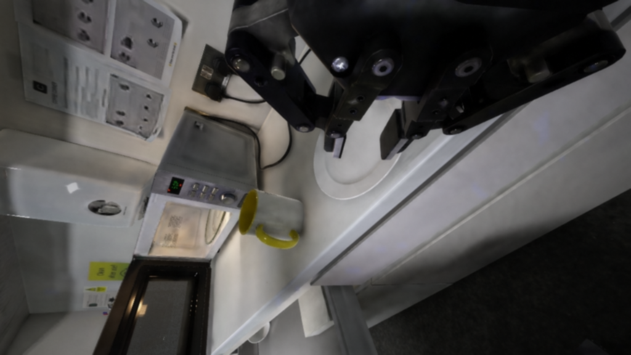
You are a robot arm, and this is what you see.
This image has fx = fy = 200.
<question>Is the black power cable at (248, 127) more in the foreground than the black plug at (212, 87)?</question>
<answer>no</answer>
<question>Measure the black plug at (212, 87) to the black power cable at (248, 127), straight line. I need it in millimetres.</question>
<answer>around 162 millimetres</answer>
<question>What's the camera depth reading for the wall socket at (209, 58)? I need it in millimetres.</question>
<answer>around 592 millimetres</answer>
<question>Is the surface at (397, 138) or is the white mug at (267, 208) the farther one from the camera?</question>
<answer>the white mug at (267, 208)</answer>
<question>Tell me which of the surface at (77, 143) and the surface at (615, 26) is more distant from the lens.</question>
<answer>the surface at (77, 143)</answer>
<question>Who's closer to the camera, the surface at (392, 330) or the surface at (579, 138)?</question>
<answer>the surface at (579, 138)</answer>
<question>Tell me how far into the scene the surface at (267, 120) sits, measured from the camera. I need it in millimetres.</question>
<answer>around 759 millimetres</answer>
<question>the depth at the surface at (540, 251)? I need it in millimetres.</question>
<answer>around 734 millimetres</answer>
